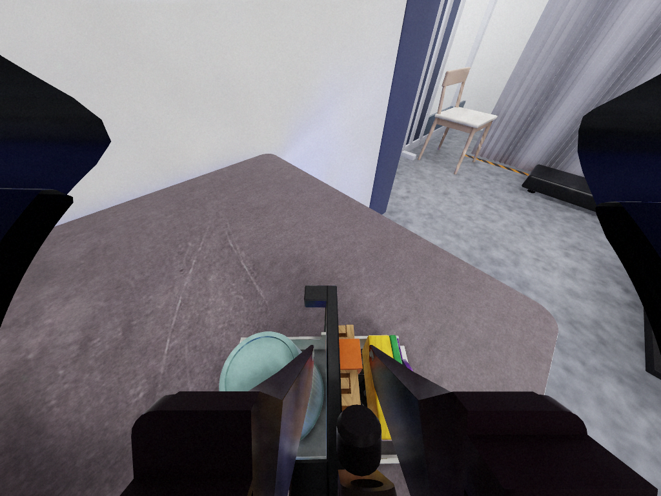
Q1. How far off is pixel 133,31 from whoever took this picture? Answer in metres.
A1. Approximately 0.374m.

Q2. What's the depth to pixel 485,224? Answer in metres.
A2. Close to 1.602m.

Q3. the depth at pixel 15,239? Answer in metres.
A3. Its depth is about 0.010m.

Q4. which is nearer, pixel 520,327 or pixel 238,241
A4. That would be pixel 520,327.

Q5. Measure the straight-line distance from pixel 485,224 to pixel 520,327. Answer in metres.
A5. I'd say 1.632m.

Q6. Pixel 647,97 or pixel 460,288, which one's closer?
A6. Closer: pixel 647,97

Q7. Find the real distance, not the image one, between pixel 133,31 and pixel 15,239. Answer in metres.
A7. About 0.635m.

